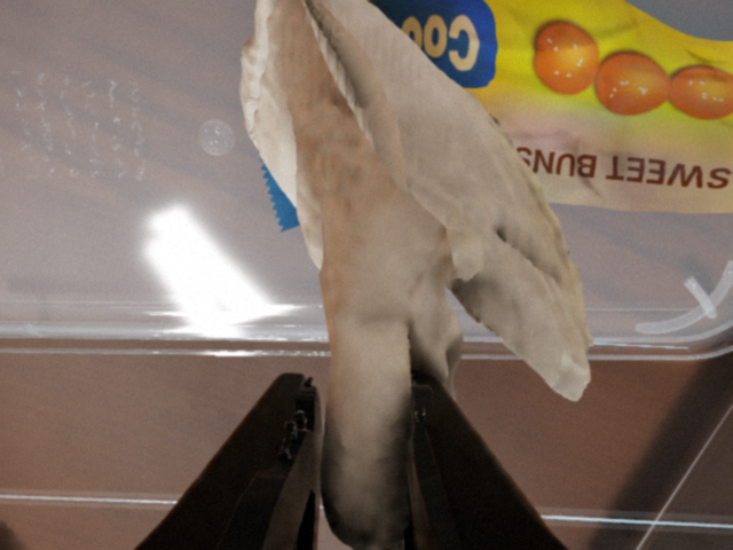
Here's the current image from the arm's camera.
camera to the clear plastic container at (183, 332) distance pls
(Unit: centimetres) It's roughly 20.5 centimetres from the lens.
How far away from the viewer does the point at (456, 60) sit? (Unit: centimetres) It's roughly 16.0 centimetres from the lens.
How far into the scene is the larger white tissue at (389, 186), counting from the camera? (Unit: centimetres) Its depth is about 8.4 centimetres.
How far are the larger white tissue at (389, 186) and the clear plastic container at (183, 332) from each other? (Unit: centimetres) About 13.5 centimetres apart.
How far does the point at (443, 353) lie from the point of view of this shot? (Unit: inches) Maybe 3.2 inches.
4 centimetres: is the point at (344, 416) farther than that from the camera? Yes
